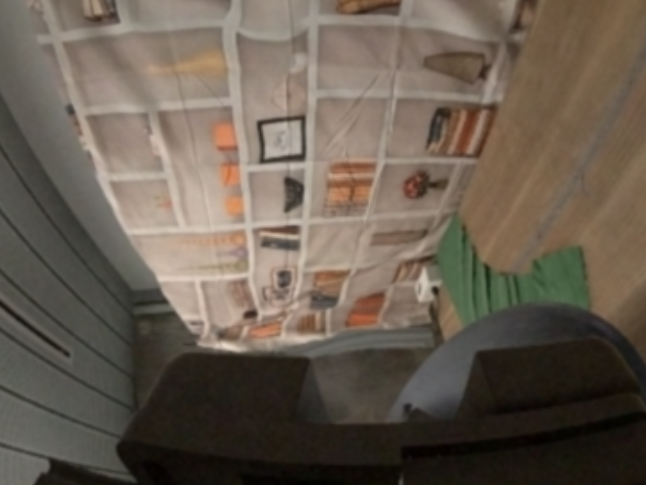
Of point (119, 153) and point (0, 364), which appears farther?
point (0, 364)

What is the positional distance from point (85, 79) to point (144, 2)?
0.188 meters

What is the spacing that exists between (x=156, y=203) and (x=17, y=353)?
3.568 feet

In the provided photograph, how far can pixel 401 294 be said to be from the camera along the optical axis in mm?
1408

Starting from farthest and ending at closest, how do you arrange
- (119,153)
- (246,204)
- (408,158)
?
(246,204), (408,158), (119,153)

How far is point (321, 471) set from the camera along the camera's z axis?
0.034 metres

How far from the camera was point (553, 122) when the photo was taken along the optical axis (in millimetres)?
578

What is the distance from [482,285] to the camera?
93.2 centimetres

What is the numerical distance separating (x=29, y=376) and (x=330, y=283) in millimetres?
1326

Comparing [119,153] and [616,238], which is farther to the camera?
[119,153]

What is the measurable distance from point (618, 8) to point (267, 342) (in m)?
1.465

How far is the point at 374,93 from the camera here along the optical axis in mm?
721

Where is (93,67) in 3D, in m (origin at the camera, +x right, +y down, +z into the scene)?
(-0.413, -0.298, 0.589)

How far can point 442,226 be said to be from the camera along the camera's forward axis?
1.100 metres

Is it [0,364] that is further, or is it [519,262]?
[0,364]

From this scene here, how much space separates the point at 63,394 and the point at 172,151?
149.7cm

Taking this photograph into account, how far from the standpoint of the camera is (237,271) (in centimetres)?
110.8

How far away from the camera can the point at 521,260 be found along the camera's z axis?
74.7 centimetres

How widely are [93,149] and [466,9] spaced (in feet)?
2.472

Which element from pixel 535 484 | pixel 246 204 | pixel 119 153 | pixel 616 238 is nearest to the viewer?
pixel 535 484

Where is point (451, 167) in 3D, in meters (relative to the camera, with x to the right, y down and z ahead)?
(0.300, -0.175, 0.898)

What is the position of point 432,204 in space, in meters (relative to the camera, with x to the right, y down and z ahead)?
(0.278, -0.095, 1.001)

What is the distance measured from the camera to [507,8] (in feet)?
1.896
